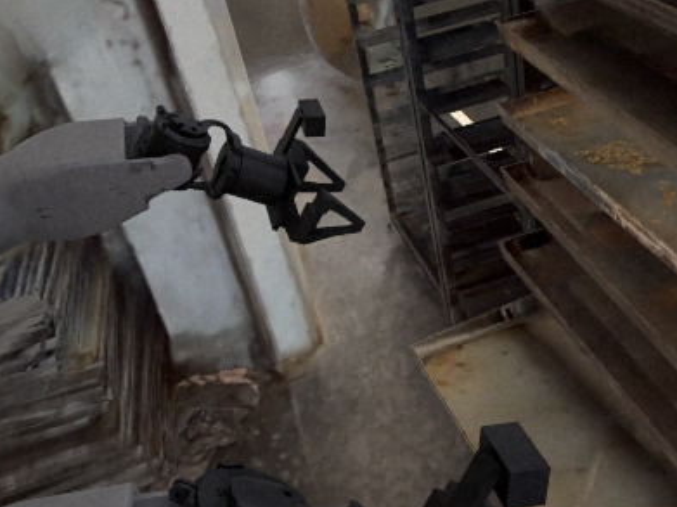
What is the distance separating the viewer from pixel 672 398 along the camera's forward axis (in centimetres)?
74.0

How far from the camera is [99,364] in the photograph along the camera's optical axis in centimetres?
144.3

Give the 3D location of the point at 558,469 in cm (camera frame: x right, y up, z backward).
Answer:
(24.1, -23.8, -81.8)

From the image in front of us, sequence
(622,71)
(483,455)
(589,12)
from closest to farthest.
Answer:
(483,455) < (622,71) < (589,12)

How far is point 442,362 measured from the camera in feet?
3.311

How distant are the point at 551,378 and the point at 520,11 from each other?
0.439 meters

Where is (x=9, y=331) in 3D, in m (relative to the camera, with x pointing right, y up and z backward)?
(-0.553, -0.133, -1.342)

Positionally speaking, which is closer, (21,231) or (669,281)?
(669,281)

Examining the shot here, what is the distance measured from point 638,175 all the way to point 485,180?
0.840m

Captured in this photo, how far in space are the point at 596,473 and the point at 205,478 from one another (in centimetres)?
55.9

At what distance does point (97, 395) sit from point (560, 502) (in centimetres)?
95.5

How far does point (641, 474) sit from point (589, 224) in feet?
0.913

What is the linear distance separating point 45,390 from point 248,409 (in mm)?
428

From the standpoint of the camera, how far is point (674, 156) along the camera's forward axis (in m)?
0.541

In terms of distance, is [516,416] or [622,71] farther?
[516,416]

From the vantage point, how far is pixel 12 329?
1341mm

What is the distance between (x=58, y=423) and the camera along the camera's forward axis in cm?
146.6

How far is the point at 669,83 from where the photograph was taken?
0.681m

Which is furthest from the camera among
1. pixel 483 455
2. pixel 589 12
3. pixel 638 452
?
pixel 589 12

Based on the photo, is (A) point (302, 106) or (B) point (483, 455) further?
(A) point (302, 106)

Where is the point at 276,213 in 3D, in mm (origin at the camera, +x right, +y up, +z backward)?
(-69, 44, -874)

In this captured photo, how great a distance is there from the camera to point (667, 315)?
68.8 centimetres

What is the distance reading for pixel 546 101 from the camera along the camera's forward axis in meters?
0.915
